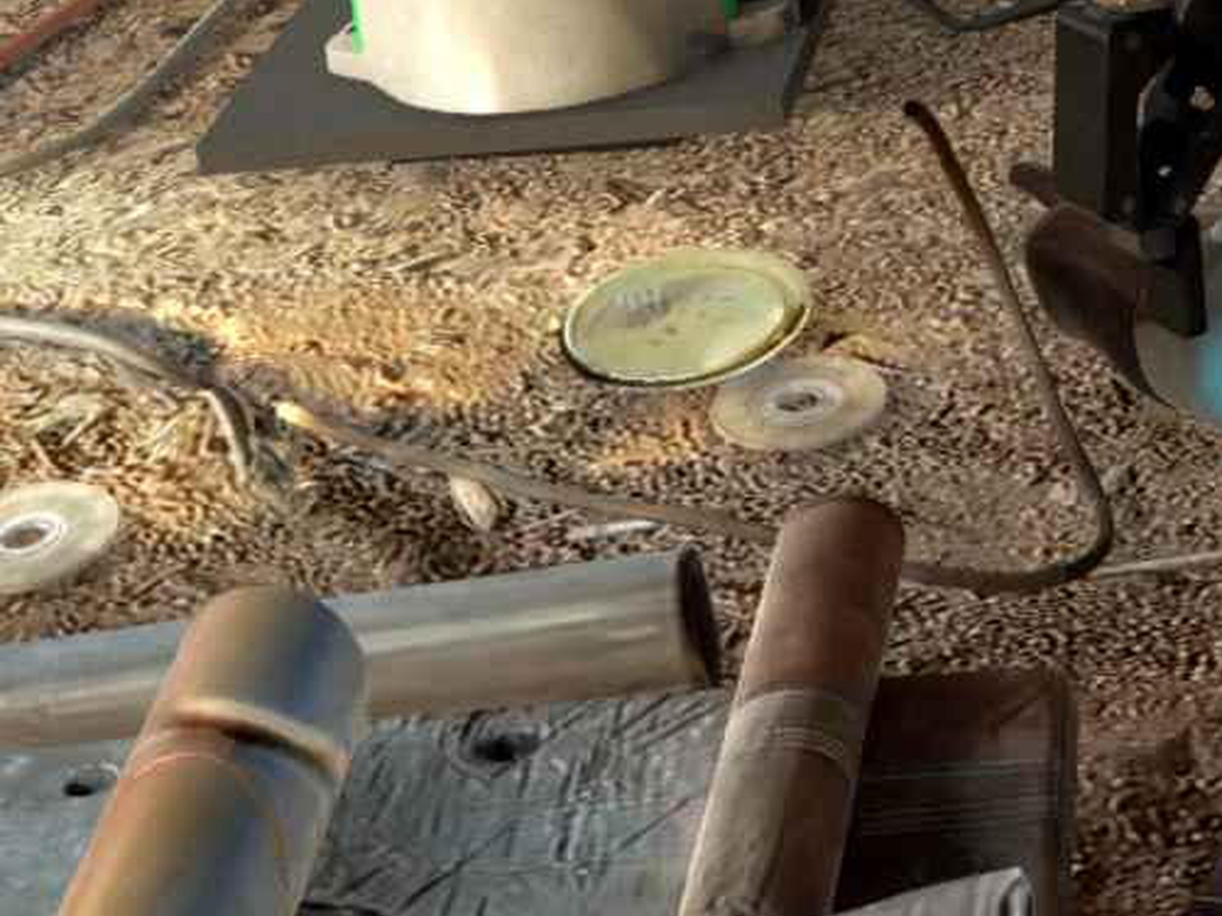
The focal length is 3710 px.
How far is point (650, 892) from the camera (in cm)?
83.9
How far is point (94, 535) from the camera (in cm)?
121.1
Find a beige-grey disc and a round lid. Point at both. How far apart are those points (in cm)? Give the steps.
Beige-grey disc: pixel (828, 378), depth ~ 126.0 cm
Round lid: pixel (623, 331), depth ~ 129.4 cm
Offset in the image plane ~ 7.3 cm
Depth offset = 129.4 - 126.0 = 3.4 cm
Distance = sqrt(offset in the image plane**2 + depth offset**2) = sqrt(7.3**2 + 3.4**2) = 8.1 cm
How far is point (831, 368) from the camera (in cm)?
126.5
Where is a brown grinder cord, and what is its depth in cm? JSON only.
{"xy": [948, 157], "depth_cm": 119.1}
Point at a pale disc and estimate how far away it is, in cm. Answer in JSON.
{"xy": [69, 505], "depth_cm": 122.9}
